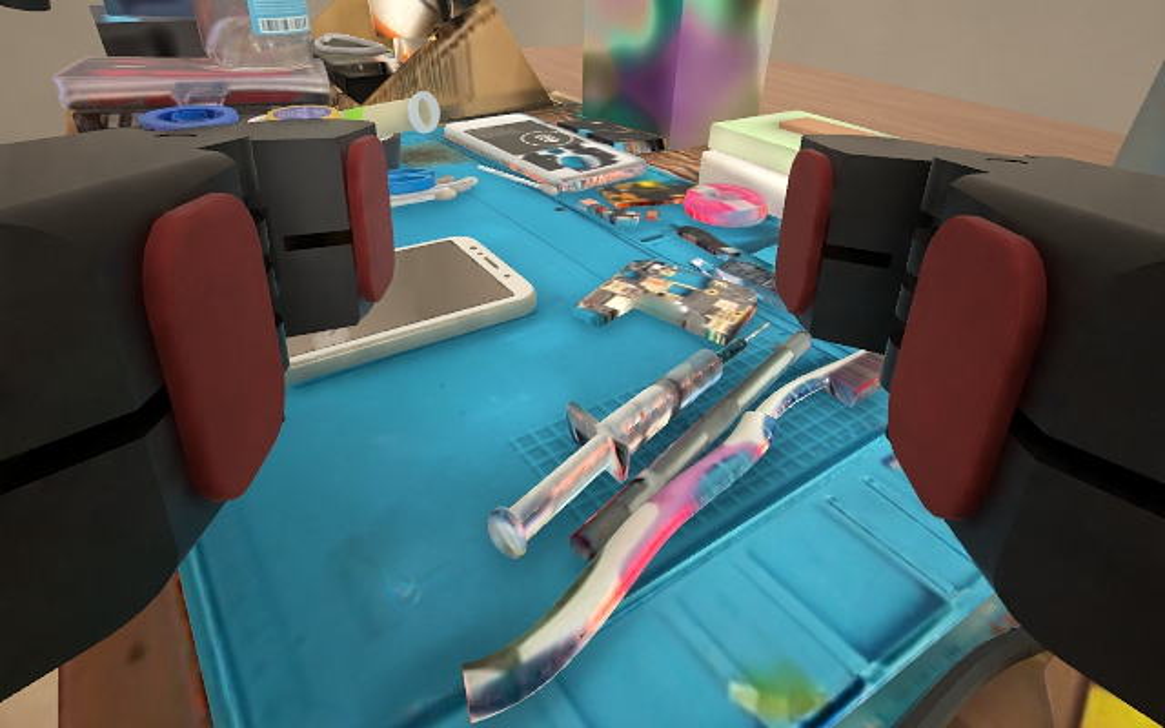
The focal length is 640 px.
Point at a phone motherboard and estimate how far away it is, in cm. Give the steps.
Position in the image: (710, 297)
Endpoints: (597, 288), (755, 311)
Size in pixels = sqrt((755 - 597)^2 + (311 - 288)^2) = 160 px
Physical size ≈ 6.6 cm
Distance from the camera = focal length * physical size / size in pixels = 640 * 6.6 / 160 = 26.4 cm
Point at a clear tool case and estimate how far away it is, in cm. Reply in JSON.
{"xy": [155, 86], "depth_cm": 40.7}
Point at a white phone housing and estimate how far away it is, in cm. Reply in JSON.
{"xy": [510, 135], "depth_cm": 45.2}
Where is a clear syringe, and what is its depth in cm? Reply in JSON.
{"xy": [659, 406], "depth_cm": 19.6}
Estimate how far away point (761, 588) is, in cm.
15.8
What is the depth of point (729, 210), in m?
0.344
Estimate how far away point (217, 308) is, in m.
0.072
